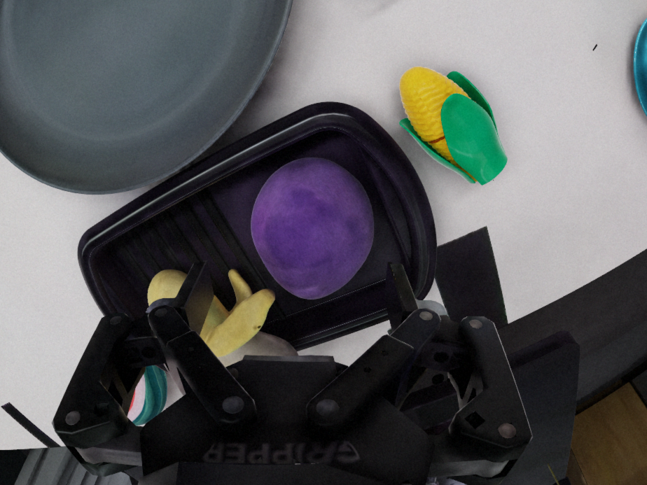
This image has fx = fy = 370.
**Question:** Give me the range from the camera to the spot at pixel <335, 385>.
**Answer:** 0.10 m

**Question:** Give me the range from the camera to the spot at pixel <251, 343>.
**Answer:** 0.23 m

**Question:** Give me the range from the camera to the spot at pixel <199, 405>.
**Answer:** 0.10 m

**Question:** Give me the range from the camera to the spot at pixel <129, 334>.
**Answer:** 0.13 m

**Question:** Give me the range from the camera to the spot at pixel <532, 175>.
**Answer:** 0.24 m

